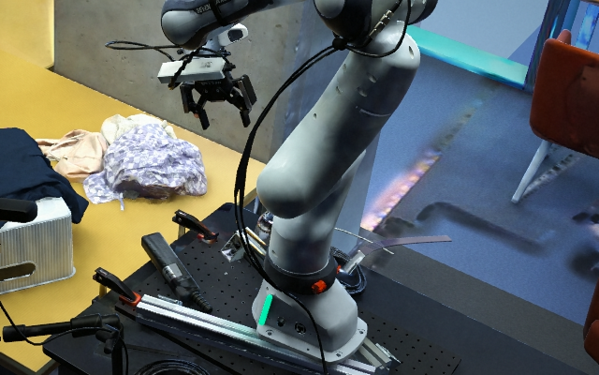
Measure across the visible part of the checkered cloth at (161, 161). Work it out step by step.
Physical span ≈ 27.6 cm
Edge pixels: (89, 175), (201, 154)
Span in pixels = sqrt((201 - 89)^2 + (175 - 154)^2) = 114 px
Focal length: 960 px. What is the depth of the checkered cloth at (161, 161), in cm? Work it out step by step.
Depth = focal length * physical span / span in pixels = 960 * 27.6 / 114 = 232.4 cm
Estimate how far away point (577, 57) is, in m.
3.335
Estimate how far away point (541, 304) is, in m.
3.363
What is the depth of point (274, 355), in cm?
174.6
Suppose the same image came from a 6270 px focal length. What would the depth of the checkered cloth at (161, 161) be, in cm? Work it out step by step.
Depth = focal length * physical span / span in pixels = 6270 * 27.6 / 114 = 1518.0 cm
